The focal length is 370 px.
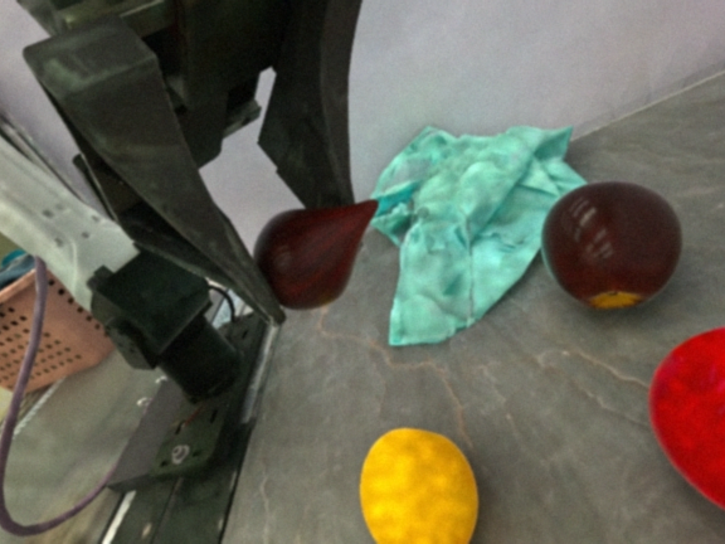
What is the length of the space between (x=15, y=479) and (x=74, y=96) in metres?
0.597

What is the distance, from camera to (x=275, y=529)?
0.799 ft

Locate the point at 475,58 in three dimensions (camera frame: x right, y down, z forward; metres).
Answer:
(0.146, -0.283, 0.504)

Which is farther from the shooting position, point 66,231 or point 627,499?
point 66,231

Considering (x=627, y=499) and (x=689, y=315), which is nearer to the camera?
(x=627, y=499)

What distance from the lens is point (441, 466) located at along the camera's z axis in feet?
0.585

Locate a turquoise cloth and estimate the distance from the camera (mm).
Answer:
(490,219), 358 mm

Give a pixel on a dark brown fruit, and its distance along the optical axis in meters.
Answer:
[617,253], 0.230 meters

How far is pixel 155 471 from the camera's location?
297mm

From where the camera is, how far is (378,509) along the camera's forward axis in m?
0.175

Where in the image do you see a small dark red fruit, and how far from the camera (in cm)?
(315, 273), 15.2 cm

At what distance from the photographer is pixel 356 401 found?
301 millimetres

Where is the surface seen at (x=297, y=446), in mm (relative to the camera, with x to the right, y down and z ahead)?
(-53, 139, 290)

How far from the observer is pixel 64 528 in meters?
0.321

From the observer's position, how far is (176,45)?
0.354 ft

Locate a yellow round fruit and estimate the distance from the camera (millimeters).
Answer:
[404,482], 173 millimeters

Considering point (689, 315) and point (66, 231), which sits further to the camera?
point (66, 231)

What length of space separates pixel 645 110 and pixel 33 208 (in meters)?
0.630

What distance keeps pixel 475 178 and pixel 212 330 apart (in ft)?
0.989

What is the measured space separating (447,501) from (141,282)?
26.1 centimetres

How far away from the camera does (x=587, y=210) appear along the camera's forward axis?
24.3 centimetres
